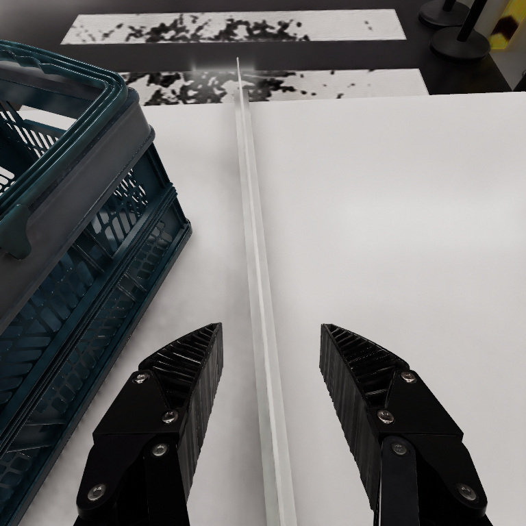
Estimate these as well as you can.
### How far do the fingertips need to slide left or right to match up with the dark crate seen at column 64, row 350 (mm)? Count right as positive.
-136

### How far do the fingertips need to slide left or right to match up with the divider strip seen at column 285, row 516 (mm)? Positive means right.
12

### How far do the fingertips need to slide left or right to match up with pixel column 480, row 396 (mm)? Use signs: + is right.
174

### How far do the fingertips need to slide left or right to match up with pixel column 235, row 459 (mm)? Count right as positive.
-25

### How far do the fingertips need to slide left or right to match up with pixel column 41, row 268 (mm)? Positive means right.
-126

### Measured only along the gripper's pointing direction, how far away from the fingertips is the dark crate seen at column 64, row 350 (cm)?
3.4

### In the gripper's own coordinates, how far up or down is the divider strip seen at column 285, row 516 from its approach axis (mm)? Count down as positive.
145

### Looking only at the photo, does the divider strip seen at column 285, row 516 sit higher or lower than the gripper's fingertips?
lower

